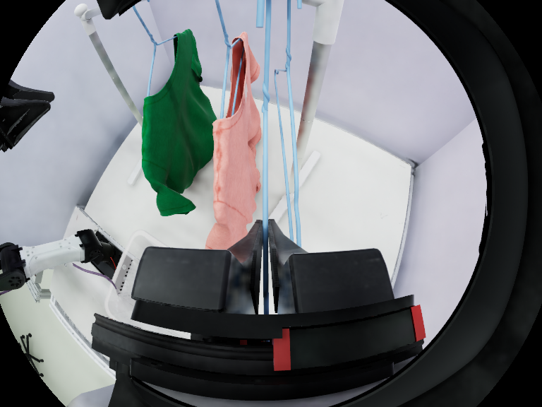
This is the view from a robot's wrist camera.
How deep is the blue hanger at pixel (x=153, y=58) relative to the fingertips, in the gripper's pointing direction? 9.2 in
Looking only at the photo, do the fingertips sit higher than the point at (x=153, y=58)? no
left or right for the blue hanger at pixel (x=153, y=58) left
